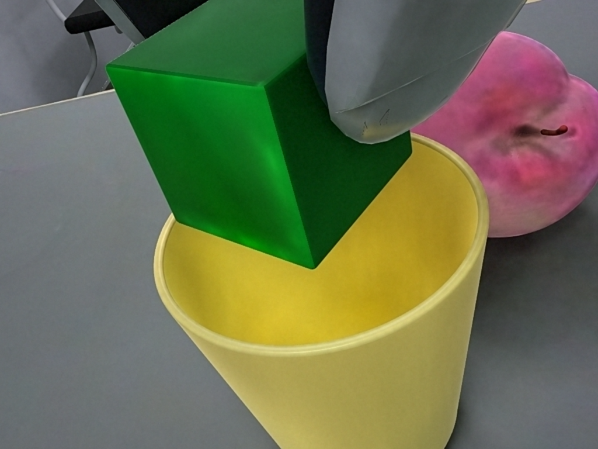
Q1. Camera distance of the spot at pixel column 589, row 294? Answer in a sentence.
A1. From where the picture was taken, the spot at pixel column 589, row 294 is about 201mm away.

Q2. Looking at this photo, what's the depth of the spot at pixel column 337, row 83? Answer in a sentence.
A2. The depth of the spot at pixel column 337, row 83 is 76mm.

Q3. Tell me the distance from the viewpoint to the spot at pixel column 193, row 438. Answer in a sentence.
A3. The distance from the camera to the spot at pixel column 193, row 438 comes out to 192mm.

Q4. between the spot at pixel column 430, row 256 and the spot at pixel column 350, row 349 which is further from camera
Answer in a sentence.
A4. Measured from the camera, the farther of the spot at pixel column 430, row 256 and the spot at pixel column 350, row 349 is the spot at pixel column 430, row 256.

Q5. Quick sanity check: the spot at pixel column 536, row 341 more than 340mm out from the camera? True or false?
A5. False.

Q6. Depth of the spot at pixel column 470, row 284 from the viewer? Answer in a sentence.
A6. The spot at pixel column 470, row 284 has a depth from the camera of 115mm.

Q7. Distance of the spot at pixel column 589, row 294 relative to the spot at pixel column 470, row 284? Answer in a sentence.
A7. distance from the spot at pixel column 470, row 284 to the spot at pixel column 589, row 294 is roughly 110mm

